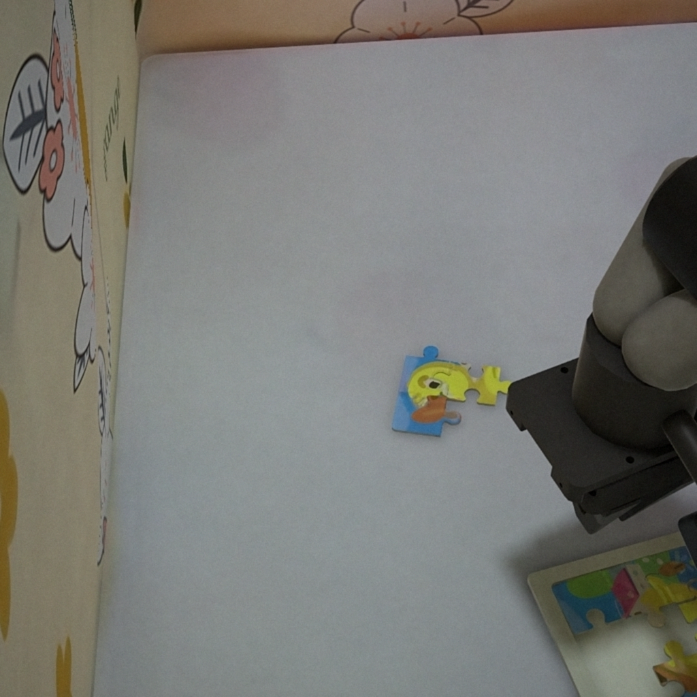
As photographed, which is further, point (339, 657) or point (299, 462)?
point (299, 462)

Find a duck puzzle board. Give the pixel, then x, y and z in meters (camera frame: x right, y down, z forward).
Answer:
[629,641], at (0.146, 0.152, 0.683)

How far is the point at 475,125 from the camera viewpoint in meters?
0.959

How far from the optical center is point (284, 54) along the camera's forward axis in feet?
3.349

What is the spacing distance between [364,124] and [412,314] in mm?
190

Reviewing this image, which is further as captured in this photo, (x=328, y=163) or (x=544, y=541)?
(x=328, y=163)

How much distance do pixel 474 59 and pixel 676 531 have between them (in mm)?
437

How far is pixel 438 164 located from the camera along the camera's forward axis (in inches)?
36.72

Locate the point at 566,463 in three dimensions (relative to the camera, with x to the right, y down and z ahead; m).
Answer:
(0.098, 0.051, 0.590)

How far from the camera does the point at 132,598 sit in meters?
0.711

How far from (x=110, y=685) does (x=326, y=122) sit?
0.458 meters

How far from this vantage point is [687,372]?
54.9cm

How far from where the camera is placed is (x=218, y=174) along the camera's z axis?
93.3cm

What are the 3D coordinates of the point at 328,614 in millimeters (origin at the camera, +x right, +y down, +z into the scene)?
(-11, 142, 702)

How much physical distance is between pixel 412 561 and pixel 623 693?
13.1 centimetres

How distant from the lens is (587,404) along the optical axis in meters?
0.595

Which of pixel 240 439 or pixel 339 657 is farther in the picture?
pixel 240 439

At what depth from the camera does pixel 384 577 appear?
71.5cm
